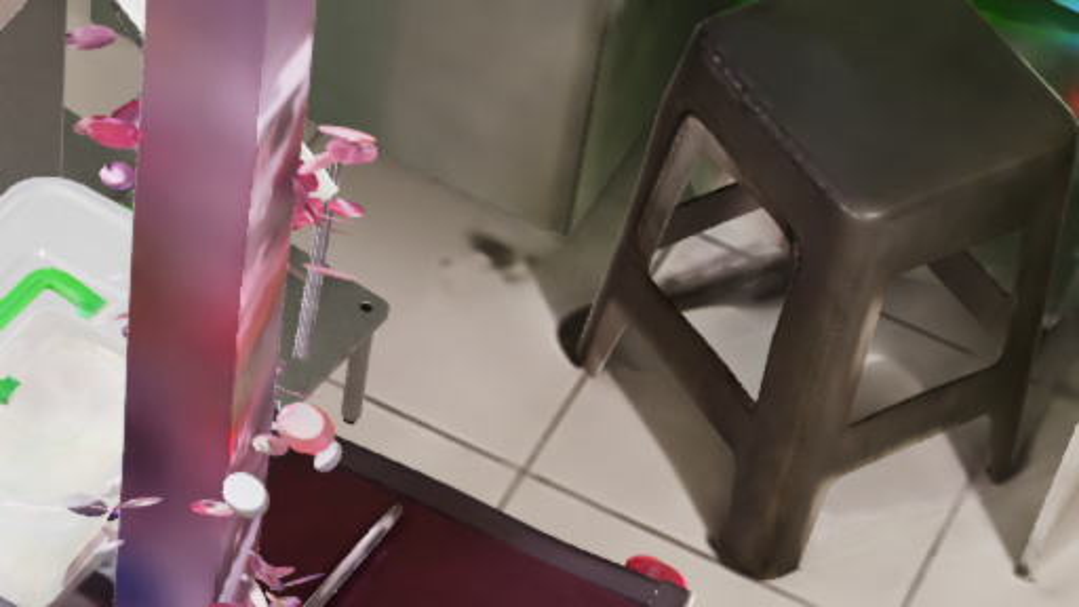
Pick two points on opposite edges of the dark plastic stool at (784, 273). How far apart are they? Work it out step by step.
Real span ≈ 42.3 cm
Edges: (617, 238), (1040, 327)
Apparent span = √((1040 − 617)² + (327 − 238)²) = 432 px
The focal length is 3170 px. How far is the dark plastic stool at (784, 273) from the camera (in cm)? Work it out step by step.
Depth = focal length × real span ÷ apparent span = 3170 × 42.3 ÷ 432 = 310.4 cm
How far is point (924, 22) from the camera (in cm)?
300.5
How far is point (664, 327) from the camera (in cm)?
313.2
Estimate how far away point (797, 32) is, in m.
2.975
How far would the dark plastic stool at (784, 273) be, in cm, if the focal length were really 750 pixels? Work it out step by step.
Depth = focal length × real span ÷ apparent span = 750 × 42.3 ÷ 432 = 73.4 cm
